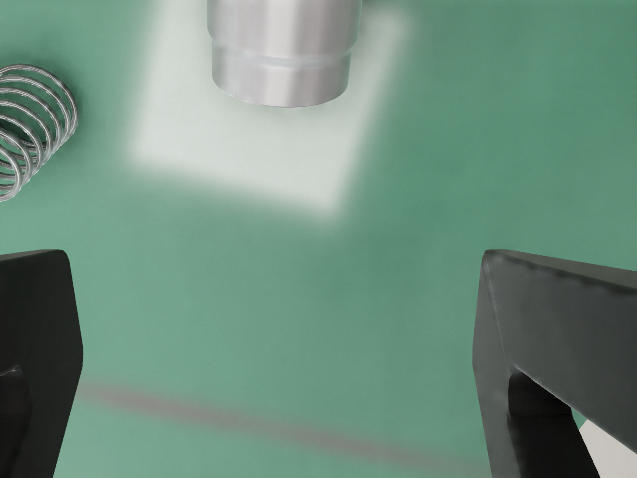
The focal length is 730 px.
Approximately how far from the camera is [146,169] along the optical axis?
157 mm

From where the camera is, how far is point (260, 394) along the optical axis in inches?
7.80

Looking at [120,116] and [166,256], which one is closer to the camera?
[120,116]

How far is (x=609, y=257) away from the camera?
16.9 centimetres

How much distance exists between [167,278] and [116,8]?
0.065 metres

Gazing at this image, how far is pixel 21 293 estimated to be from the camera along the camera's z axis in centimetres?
6.5

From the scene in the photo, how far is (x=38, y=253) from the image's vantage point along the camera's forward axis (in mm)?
70

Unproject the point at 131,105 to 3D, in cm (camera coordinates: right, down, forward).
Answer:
(-3.8, -2.7, 14.8)

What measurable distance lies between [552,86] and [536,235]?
37 mm

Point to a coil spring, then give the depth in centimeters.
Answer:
(15, 166), 12.5 centimeters

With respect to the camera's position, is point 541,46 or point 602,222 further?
point 602,222

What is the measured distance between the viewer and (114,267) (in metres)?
0.173

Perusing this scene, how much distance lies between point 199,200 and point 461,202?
0.058 meters

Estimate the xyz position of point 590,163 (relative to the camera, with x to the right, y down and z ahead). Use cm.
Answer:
(5.8, -1.6, 15.5)

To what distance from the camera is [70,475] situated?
22.0 cm

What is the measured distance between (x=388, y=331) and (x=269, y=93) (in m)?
0.084

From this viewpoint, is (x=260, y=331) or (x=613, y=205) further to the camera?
(x=260, y=331)

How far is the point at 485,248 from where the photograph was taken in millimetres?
168
